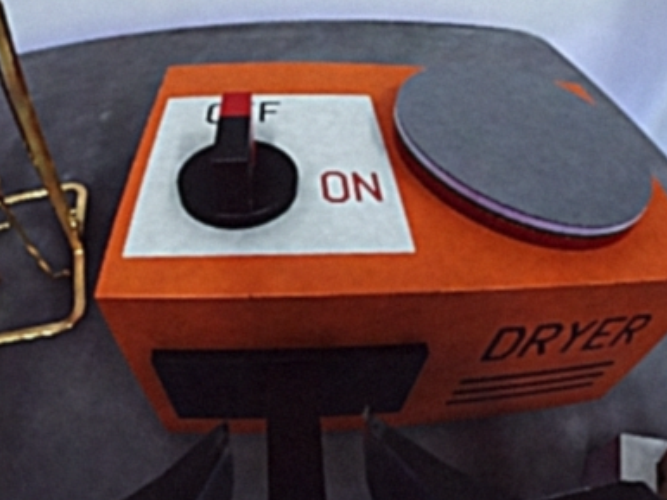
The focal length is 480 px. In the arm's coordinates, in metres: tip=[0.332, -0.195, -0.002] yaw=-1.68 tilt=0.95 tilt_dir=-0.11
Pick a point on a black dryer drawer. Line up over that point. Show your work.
Black dryer drawer: pixel (199, 393)
Going straight down, the gripper lands at: (297, 440)
Error right in the picture ≈ -0.033 m
Error up in the picture ≈ 0.026 m
Picture right, in the arm's axes = (cos(yaw), sin(yaw)) = (cos(-1.68), sin(-1.68)) = (-0.109, -0.994)
Picture up, in the arm's axes = (-sin(yaw), cos(yaw)) = (0.994, -0.109)
Move = error right · picture right + error up · picture up = -0.033 · (-0.109, -0.994) + 0.026 · (0.994, -0.109) = (0.029, 0.030) m
Goal = tip + move = (0.332, -0.195) + (0.029, 0.030) = (0.361, -0.165) m
Length of the move = √(0.029² + 0.030²) = 0.042 m
Lined up before moving (within 0.02 m)? 0.042 ≥ 0.02, so no
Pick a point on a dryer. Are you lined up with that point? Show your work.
Dryer: pixel (241, 263)
Going straight down, the gripper lands at: (297, 440)
Error right in the picture ≈ -0.015 m
Error up in the picture ≈ 0.042 m
Picture right, in the arm's axes = (cos(yaw), sin(yaw)) = (cos(-1.68), sin(-1.68)) = (-0.109, -0.994)
Picture up, in the arm's axes = (-sin(yaw), cos(yaw)) = (0.994, -0.109)
Move = error right · picture right + error up · picture up = -0.015 · (-0.109, -0.994) + 0.042 · (0.994, -0.109) = (0.043, 0.010) m
Goal = tip + move = (0.332, -0.195) + (0.043, 0.010) = (0.375, -0.185) m
Length of the move = √(0.043² + 0.010²) = 0.044 m
Lined up (within 0.02 m)? 0.044 ≥ 0.02, so no
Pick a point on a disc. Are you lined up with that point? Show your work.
Disc: pixel (460, 127)
Going straight down, the gripper lands at: (297, 440)
Error right in the picture ≈ 0.065 m
Error up in the picture ≈ 0.096 m
Picture right, in the arm's axes = (cos(yaw), sin(yaw)) = (cos(-1.68), sin(-1.68)) = (-0.109, -0.994)
Picture up, in the arm's axes = (-sin(yaw), cos(yaw)) = (0.994, -0.109)
Move = error right · picture right + error up · picture up = 0.065 · (-0.109, -0.994) + 0.096 · (0.994, -0.109) = (0.088, -0.075) m
Goal = tip + move = (0.332, -0.195) + (0.088, -0.075) = (0.420, -0.270) m
Length of the move = √(0.088² + (-0.075)²) = 0.116 m
Lined up (within 0.02 m)? 0.116 ≥ 0.02, so no
